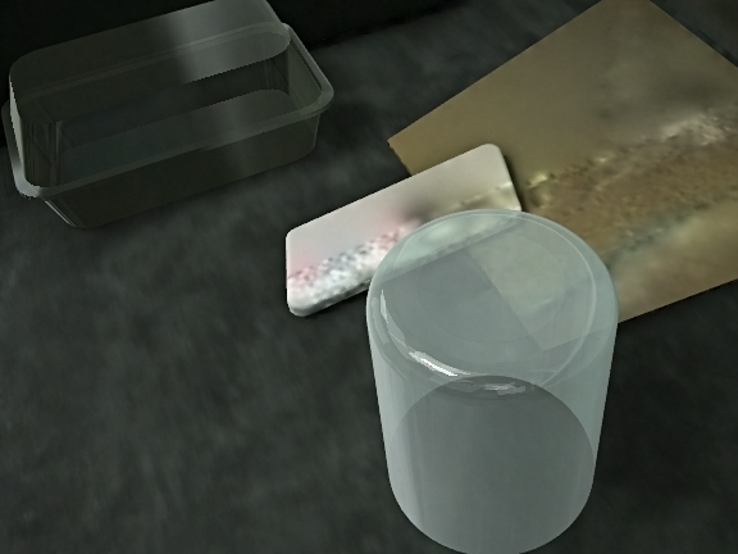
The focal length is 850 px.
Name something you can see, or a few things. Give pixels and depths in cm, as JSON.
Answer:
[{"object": "translucent cylindrical container", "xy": [502, 440], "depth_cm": 21.5}, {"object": "rectangular container", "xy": [110, 92], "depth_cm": 35.8}]

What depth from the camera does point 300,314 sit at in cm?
33.5

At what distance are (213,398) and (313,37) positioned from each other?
22.5 cm

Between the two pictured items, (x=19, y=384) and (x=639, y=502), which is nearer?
(x=639, y=502)

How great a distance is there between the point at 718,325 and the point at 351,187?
16.7cm

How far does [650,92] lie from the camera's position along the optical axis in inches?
16.08

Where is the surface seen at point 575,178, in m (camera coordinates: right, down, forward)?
(0.091, -0.043, 0.372)

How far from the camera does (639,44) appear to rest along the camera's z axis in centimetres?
43.7

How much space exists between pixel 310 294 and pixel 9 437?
119 mm

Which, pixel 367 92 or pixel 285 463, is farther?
pixel 367 92

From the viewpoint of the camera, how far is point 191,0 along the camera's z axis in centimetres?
42.0

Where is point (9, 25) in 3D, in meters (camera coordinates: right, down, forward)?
(-0.162, -0.113, 0.395)

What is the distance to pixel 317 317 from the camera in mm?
337

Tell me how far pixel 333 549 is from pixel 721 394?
14.4cm

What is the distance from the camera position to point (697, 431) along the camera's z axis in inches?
11.22

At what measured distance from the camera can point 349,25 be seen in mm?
463

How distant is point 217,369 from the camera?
0.325 meters

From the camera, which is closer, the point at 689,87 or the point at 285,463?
the point at 285,463
